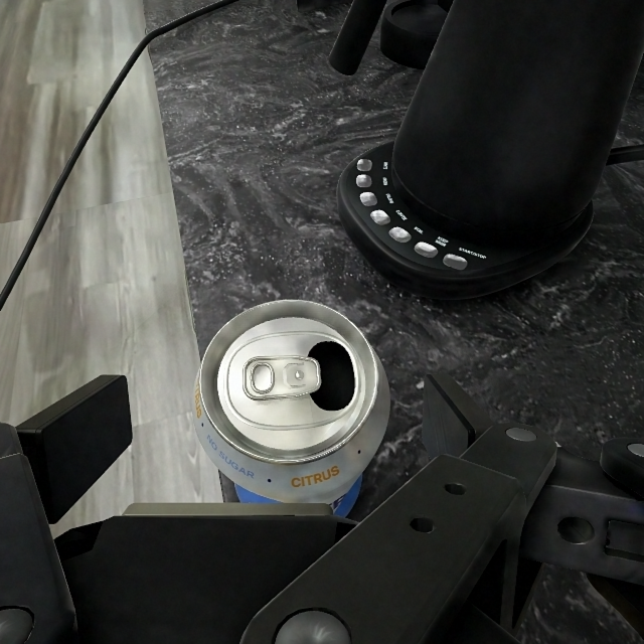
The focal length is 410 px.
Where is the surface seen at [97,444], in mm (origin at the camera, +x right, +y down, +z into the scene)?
(-56, 31, 103)

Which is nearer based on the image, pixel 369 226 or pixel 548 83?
pixel 548 83

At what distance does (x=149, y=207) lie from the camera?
1.635m

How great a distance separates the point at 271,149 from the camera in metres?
0.387

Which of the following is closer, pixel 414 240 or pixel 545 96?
pixel 545 96

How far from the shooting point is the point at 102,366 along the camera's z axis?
1.228m

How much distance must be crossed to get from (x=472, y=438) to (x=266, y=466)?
0.058 metres

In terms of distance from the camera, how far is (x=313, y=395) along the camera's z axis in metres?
0.135

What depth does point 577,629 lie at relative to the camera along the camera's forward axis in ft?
0.596

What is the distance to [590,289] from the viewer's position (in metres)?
0.292

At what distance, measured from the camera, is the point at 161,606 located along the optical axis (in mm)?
42

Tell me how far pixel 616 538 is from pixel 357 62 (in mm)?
319

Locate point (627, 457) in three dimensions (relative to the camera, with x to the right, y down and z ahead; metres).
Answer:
(0.049, 0.022, 0.066)

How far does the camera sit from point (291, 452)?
4.54 inches

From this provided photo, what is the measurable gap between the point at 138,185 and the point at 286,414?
1861 mm

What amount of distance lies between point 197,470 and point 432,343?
0.957 metres

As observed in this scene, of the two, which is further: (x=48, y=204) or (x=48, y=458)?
(x=48, y=204)
